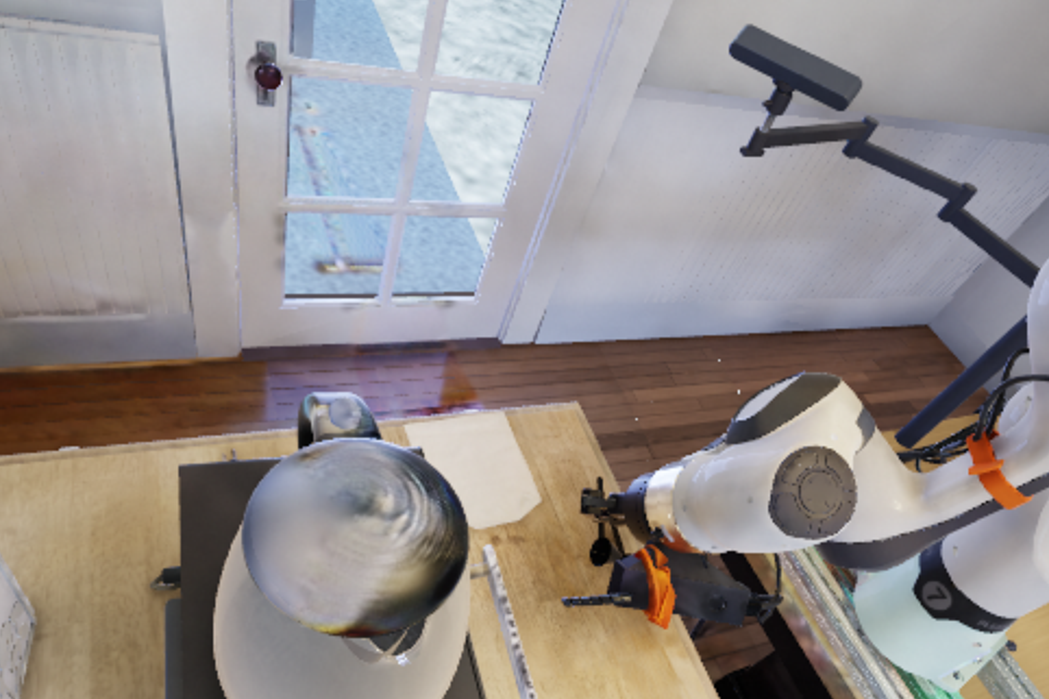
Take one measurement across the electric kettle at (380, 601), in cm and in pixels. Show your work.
Physical size ≈ 13.6 cm
Endpoints: (232, 542), (465, 635)
Apparent size = √((465 − 232)² + (635 − 542)²) = 251 px
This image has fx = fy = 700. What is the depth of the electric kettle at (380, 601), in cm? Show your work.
Distance from the camera = focal length × physical size / apparent size = 700 × 13.6 / 251 = 37.9 cm
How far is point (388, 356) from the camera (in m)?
2.230
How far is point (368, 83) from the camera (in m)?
1.570
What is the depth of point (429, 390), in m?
2.184
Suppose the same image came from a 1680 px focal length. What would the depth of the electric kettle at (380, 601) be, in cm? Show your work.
Distance from the camera = focal length × physical size / apparent size = 1680 × 13.6 / 251 = 91.0 cm
